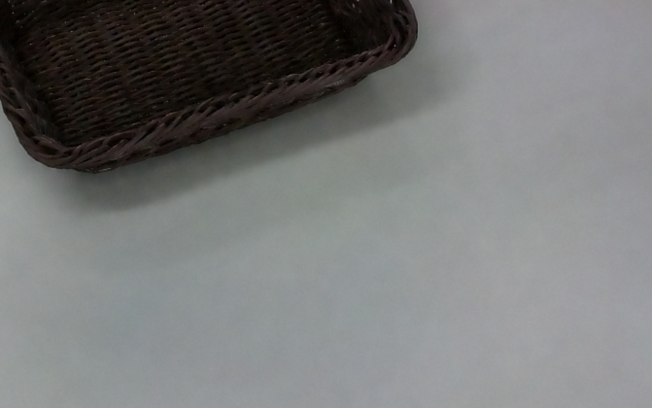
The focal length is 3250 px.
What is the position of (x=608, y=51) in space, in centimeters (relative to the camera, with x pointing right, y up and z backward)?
(20.6, 11.1, -237.2)

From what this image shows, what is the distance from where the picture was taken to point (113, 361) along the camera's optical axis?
2.21 meters

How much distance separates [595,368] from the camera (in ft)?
7.30

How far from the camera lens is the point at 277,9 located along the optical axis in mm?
2381

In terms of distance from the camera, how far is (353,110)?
2.33 meters

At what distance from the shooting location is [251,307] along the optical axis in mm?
2241

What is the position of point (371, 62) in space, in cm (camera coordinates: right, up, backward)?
(3.2, 9.9, -227.4)

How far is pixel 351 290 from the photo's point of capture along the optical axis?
225.2 cm

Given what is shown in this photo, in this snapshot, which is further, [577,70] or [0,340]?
[577,70]

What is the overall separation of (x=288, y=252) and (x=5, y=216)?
20.0 centimetres

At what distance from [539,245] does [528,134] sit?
0.308 ft

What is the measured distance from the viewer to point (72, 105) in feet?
7.57

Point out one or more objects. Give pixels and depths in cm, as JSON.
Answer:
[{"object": "dark brown wicker basket", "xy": [21, 104], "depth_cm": 224.3}]

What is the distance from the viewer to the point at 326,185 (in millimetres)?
2299

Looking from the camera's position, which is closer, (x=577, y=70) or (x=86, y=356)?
(x=86, y=356)

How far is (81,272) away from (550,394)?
1.098 ft

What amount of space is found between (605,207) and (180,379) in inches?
13.04
